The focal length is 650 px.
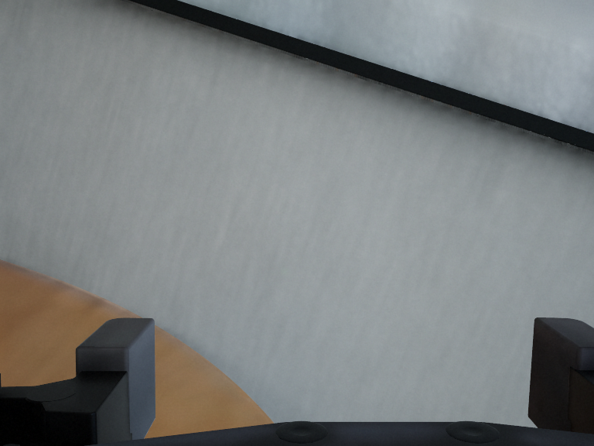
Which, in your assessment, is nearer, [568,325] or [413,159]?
[568,325]

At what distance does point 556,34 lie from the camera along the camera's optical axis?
42.5cm

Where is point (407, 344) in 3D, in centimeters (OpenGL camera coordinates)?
(8.3, -9.2, -49.1)

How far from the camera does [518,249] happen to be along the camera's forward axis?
46.5 cm

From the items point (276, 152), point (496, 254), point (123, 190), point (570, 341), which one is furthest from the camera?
point (123, 190)

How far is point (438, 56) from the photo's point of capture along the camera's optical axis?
44.4 cm

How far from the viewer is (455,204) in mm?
473

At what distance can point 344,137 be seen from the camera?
48.9 centimetres

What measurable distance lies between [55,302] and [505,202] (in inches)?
13.72

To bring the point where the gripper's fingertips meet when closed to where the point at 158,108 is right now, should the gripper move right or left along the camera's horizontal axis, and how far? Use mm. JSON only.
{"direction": "left", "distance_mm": 119}

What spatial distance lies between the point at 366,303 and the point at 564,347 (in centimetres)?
39.8

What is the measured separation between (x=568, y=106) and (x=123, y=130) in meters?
0.34

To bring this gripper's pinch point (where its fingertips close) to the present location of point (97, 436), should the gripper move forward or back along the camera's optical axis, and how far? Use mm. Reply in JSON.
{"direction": "back", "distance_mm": 29}

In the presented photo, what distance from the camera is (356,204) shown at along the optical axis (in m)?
0.49

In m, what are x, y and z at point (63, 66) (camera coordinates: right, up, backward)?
(-0.193, 0.130, -0.541)

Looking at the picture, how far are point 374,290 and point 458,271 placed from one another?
63 mm

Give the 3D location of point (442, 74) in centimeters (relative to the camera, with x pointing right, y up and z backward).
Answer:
(9.9, 10.1, -44.5)

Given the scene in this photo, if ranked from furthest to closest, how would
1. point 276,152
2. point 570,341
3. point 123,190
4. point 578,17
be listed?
point 123,190 > point 276,152 > point 578,17 > point 570,341

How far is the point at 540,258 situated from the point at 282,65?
23.6 centimetres

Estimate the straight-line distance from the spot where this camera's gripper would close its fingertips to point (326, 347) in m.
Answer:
0.40

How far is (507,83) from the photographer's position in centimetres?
43.5

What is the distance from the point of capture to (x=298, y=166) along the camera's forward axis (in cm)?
49.9

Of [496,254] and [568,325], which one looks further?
[496,254]

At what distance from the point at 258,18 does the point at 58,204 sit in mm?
234

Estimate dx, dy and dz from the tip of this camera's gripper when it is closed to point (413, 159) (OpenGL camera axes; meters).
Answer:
(0.077, 0.073, -0.367)

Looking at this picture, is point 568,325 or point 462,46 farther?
point 462,46

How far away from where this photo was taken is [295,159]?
1.639 feet
